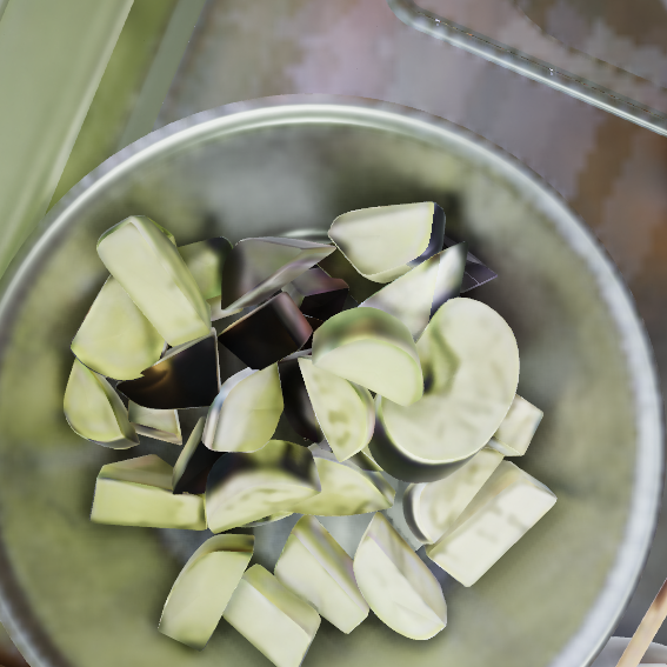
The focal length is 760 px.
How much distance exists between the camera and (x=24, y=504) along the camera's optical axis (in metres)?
0.302

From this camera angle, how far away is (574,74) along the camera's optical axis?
0.373 m

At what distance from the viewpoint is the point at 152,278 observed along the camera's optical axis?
11.81 inches

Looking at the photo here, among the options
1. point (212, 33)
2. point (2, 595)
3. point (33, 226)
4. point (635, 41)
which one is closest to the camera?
point (2, 595)

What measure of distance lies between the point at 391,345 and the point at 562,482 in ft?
0.357

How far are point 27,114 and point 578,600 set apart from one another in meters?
0.276

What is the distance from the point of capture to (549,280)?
12.38 inches

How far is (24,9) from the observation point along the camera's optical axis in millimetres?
241

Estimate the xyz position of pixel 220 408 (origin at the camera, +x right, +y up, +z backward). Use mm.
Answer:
(-44, -29, -298)

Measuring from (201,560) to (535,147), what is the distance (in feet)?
0.795

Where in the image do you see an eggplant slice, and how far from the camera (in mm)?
(158, 266), 299 mm

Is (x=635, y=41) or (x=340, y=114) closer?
(x=340, y=114)

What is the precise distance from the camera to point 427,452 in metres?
0.303

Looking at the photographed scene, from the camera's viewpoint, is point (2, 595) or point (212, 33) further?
point (212, 33)

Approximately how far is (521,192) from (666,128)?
4.68 inches

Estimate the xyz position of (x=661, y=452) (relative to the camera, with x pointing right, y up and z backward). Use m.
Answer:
(0.126, -0.046, -0.291)

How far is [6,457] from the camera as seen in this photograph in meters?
0.296

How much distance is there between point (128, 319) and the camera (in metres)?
0.314
